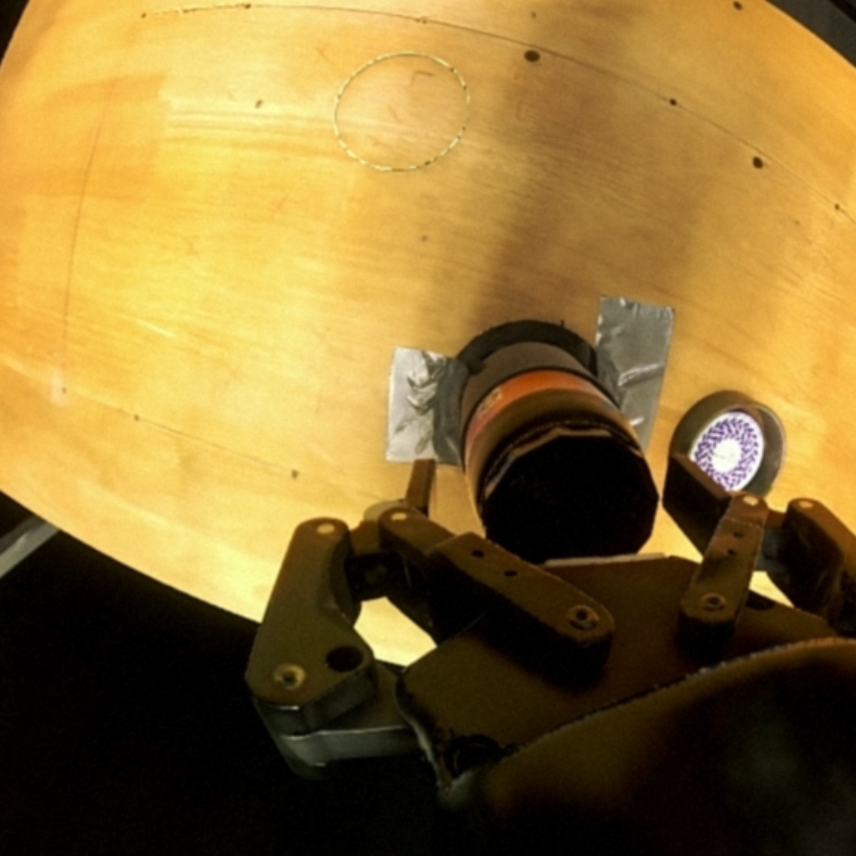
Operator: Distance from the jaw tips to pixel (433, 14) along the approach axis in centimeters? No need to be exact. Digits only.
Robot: 11
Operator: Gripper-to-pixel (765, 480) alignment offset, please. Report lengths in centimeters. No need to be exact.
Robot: right: 18, down: 6
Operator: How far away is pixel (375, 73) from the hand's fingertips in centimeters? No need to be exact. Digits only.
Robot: 24
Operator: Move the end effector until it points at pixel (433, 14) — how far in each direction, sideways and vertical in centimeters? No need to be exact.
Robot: left: 5, up: 24
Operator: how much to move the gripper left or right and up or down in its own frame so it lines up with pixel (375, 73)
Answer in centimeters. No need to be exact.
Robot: left: 8, up: 20
